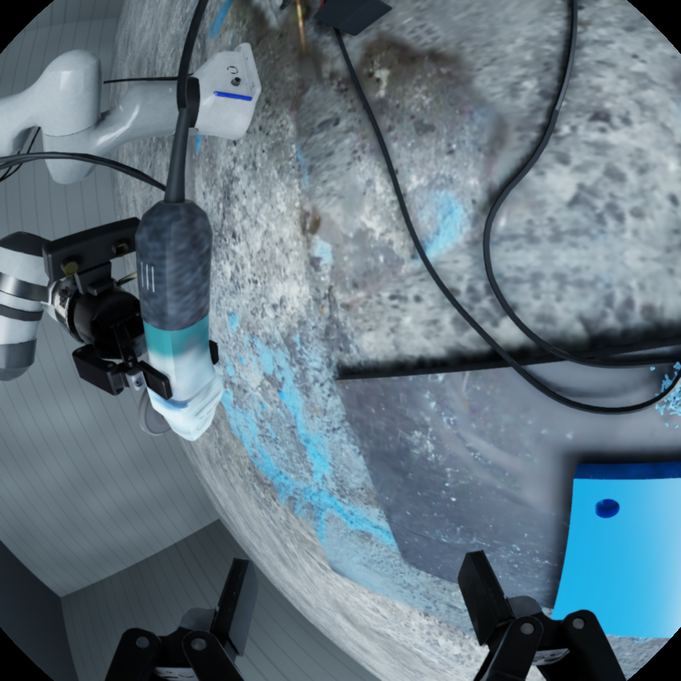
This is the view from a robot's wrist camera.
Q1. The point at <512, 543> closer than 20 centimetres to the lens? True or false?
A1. false

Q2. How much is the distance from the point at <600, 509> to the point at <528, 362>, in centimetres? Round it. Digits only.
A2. 19

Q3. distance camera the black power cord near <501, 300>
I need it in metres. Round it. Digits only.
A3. 0.26

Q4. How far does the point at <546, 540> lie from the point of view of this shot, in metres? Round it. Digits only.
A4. 0.28

